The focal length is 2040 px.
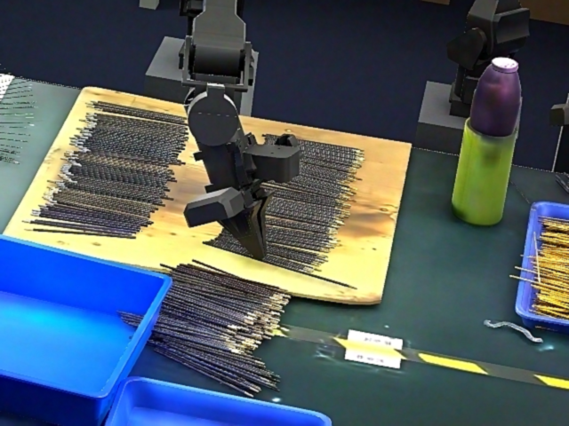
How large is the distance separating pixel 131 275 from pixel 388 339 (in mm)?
305

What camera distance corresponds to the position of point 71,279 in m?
2.289

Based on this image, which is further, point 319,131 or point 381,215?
point 319,131

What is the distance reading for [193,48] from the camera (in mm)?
2352

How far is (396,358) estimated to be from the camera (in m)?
2.294

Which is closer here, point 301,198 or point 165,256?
point 165,256

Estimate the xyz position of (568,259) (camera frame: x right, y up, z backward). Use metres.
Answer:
(0.350, -0.058, -2.511)

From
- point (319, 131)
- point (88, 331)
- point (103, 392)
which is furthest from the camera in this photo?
point (319, 131)

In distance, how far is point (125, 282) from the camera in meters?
2.276

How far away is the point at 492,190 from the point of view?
256.0 centimetres

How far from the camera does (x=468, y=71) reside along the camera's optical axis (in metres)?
2.834

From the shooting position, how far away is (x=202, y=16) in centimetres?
238.0

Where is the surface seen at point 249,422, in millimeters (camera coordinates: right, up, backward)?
(-37, -221, -2136)

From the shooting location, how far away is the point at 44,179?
2.537m

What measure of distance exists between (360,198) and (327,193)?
0.043m

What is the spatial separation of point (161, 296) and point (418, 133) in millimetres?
728

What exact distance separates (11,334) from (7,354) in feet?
0.135
